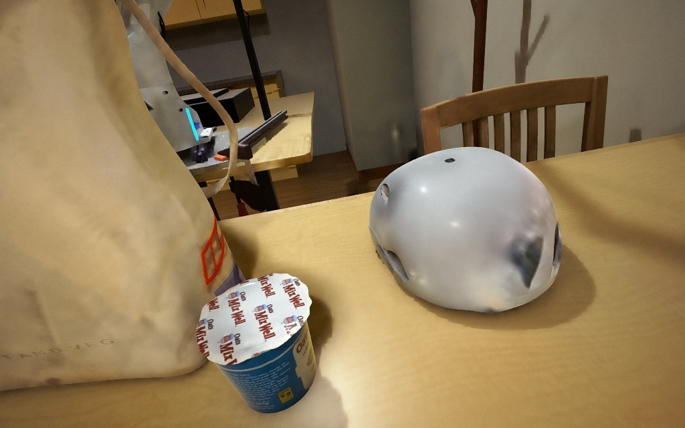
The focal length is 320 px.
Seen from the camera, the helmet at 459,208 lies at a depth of 325 mm.
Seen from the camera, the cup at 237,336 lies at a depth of 246 mm.
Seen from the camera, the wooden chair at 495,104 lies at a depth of 814 mm.
